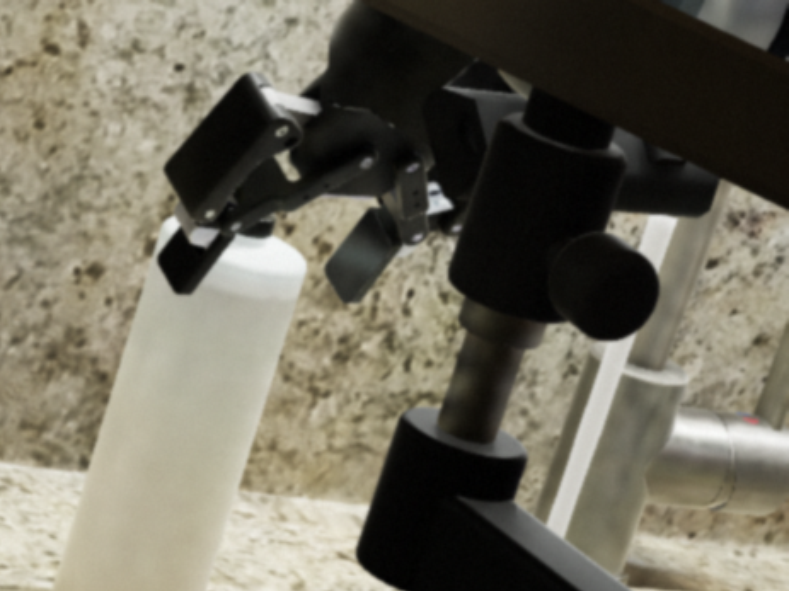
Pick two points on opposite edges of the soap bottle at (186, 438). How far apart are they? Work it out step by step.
Real size ≈ 6.2 cm
Edges: (105, 414), (248, 458)
Size in pixels = √((248 - 105)² + (458 - 414)²) = 150 px
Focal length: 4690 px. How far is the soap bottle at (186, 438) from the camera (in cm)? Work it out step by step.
Distance = focal length · real size / size in pixels = 4690 · 6.2 / 150 = 193.9 cm
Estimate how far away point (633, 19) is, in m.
1.088
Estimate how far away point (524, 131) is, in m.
1.107
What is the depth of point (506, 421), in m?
2.235
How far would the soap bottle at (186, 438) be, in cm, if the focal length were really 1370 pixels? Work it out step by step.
Distance = focal length · real size / size in pixels = 1370 · 6.2 / 150 = 56.6 cm
